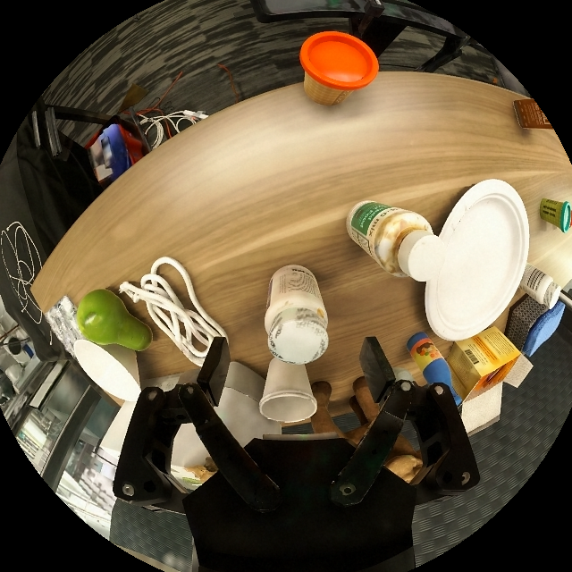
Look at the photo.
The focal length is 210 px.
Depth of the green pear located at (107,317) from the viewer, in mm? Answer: 173 millimeters
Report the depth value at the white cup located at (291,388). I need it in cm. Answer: 19.7 centimeters
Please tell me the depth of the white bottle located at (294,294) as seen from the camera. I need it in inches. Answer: 5.7 inches
